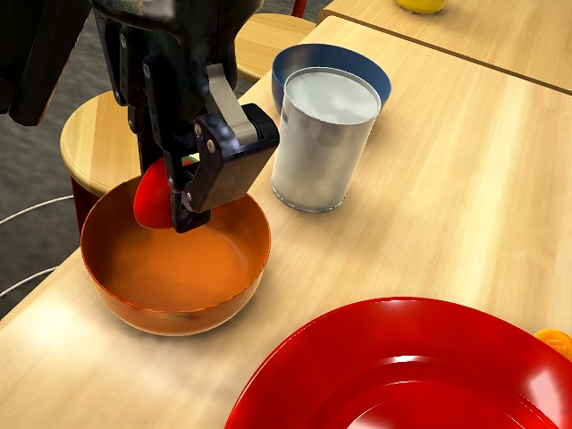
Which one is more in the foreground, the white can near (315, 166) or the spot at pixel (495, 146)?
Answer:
white can near (315, 166)
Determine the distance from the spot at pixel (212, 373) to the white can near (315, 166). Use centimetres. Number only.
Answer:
16.5
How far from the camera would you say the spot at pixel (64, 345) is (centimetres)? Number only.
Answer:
29.4
